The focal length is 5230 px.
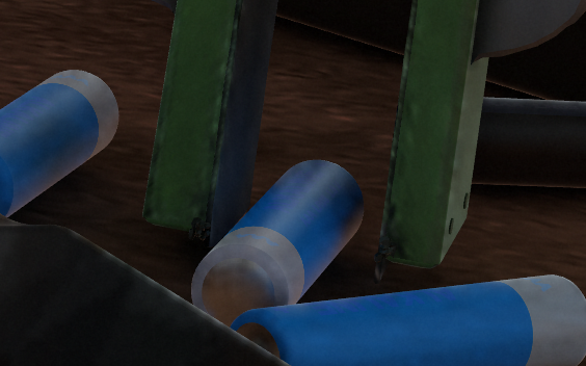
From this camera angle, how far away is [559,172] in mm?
625

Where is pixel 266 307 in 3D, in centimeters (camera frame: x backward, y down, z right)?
(-54.4, 1.3, -0.3)

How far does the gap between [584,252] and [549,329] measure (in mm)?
62

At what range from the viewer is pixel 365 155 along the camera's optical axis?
63.4 cm

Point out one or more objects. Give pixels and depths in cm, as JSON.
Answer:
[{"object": "blue battery", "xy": [456, 333], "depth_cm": 53.3}]

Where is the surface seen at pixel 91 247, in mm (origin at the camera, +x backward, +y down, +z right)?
(-489, 6, -19)

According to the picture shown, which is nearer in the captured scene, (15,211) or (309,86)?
(15,211)

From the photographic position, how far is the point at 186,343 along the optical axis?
1.527 feet

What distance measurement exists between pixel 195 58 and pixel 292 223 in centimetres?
2.3

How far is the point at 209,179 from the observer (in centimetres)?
57.0

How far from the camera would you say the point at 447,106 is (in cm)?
56.3

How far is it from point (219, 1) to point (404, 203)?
0.030m

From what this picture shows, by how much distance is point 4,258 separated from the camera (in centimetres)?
48.2

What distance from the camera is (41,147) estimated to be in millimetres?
579

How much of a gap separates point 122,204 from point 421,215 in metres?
0.045

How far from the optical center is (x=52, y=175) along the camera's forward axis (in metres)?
0.583
